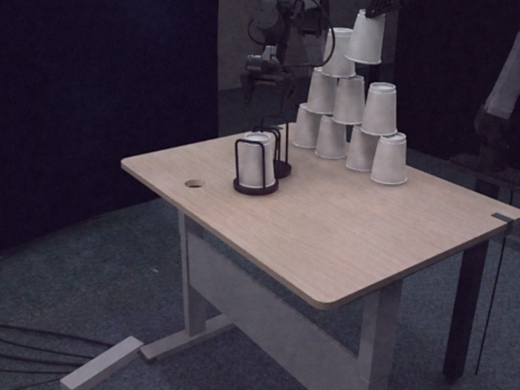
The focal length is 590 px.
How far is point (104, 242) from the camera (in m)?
2.433
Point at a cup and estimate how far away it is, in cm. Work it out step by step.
Pixel: (367, 42)
Edge pixels: (361, 62), (372, 18)
Size in the image = √((372 - 361)² + (62 - 18)²) = 45 px
Real size ≈ 10.1 cm
Distance from the camera = focal length × real size / size in the image = 590 × 10.1 / 45 = 132.4 cm
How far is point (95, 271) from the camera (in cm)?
223.1
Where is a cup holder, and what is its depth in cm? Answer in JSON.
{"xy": [279, 168], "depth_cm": 141.8}
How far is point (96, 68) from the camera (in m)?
2.403
